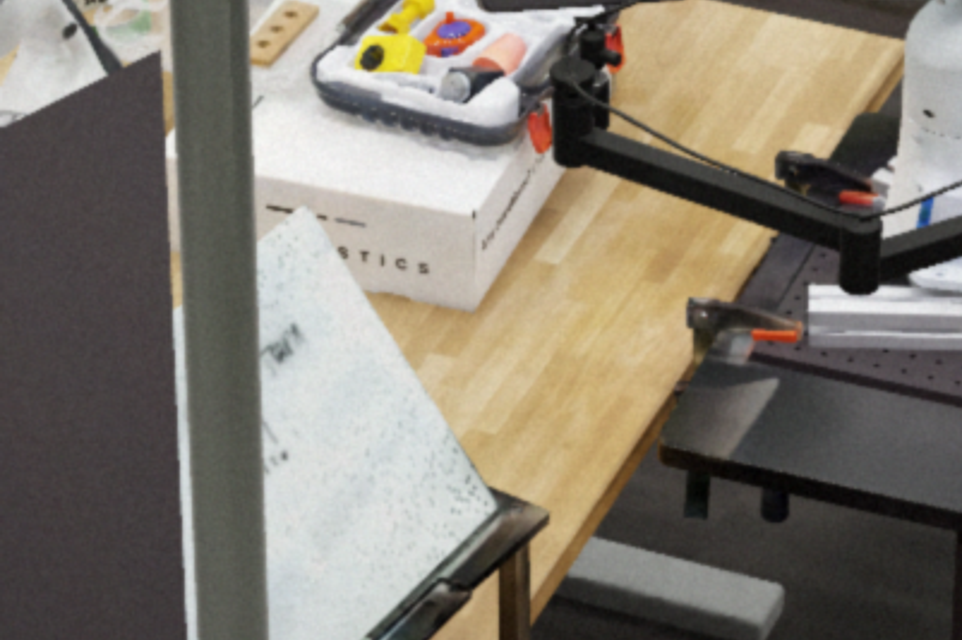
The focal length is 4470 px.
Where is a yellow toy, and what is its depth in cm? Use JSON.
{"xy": [373, 61], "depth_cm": 437.2}
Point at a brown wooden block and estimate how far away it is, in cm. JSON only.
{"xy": [272, 37], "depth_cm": 448.1}
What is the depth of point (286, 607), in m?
3.495
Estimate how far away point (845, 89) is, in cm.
465.1
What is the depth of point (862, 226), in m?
3.509
